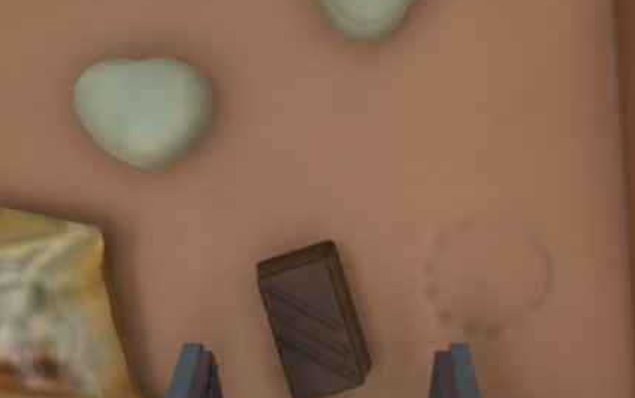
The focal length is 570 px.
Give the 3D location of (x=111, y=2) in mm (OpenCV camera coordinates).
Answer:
(-56, -53, 156)

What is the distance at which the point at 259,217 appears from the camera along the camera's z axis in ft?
0.513

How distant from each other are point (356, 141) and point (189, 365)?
2.84 inches

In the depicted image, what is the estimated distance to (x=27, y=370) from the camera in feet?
0.472

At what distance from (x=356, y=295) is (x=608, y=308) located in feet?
0.225

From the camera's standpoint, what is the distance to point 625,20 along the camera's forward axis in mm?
144

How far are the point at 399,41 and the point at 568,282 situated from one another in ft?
0.262

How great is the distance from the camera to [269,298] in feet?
0.465

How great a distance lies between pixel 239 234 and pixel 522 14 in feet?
0.320

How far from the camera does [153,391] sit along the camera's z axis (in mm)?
160

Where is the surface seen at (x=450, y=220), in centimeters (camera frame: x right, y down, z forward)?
(3.6, 0.6, 15.4)

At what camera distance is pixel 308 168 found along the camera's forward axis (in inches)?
6.10

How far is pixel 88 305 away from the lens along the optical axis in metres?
0.143

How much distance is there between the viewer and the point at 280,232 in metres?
0.156

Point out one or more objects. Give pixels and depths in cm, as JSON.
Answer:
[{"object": "brown chocolate bar", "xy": [313, 335], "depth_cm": 14.1}]
